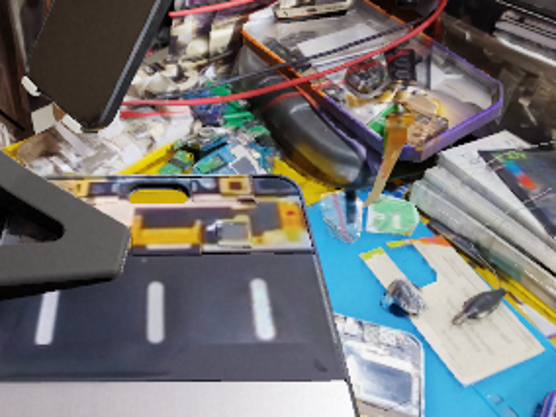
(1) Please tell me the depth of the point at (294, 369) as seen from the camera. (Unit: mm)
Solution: Approximately 121 millimetres
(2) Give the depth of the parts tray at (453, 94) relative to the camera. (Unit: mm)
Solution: Approximately 391 millimetres
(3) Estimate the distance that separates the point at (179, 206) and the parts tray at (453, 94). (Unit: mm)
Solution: Approximately 289 millimetres
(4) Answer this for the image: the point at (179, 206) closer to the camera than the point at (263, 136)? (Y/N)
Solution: Y
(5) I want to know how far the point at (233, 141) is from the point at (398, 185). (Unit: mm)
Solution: Approximately 113 millimetres
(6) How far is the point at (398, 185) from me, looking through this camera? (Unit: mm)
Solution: Approximately 407 millimetres
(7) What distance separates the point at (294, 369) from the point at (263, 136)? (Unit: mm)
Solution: Approximately 297 millimetres
